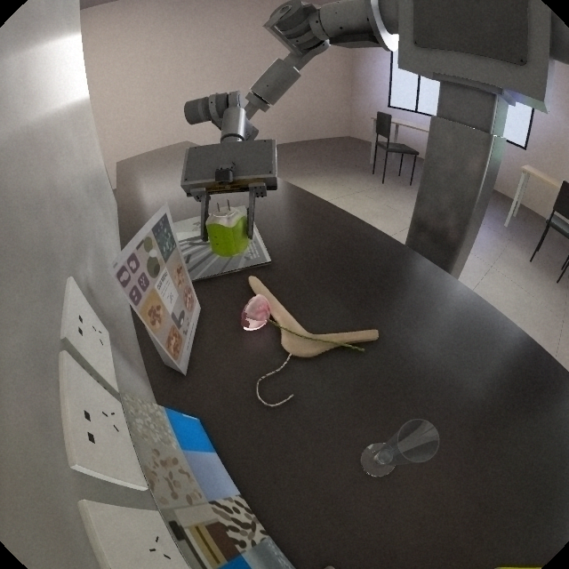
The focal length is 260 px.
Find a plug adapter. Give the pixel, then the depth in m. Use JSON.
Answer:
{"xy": [229, 242], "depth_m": 0.396}

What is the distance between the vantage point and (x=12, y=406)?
0.062 meters

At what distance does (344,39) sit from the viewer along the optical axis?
46.0 cm

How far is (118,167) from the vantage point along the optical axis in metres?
1.458

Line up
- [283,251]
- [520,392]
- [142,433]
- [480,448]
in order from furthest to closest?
[283,251], [520,392], [480,448], [142,433]

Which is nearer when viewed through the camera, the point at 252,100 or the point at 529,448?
the point at 529,448

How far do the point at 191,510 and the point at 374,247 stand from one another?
59.7 centimetres

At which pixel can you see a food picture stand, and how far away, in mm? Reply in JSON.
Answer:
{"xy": [160, 292], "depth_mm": 319}

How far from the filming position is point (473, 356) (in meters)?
0.358

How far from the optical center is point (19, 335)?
0.291 feet

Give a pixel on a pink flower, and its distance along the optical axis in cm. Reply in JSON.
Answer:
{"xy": [251, 311], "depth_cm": 39.5}

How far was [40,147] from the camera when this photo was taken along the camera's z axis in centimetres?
16.8

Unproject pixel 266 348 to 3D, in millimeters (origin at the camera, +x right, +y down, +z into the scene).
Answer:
(-28, 99, 398)

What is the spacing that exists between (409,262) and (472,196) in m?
0.208

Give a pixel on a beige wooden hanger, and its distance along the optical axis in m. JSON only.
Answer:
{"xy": [367, 335], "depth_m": 0.400}

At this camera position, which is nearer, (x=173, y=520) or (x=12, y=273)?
(x=12, y=273)

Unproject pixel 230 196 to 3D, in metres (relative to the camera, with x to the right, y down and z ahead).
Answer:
(-0.182, -0.299, 0.848)

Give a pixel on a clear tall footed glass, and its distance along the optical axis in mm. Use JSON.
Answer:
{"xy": [403, 448], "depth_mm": 220}

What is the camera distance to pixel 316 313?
45.0 centimetres

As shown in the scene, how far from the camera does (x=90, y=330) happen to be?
19.2cm

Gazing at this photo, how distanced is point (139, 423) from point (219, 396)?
0.149 meters

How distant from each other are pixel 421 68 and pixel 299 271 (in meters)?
0.519
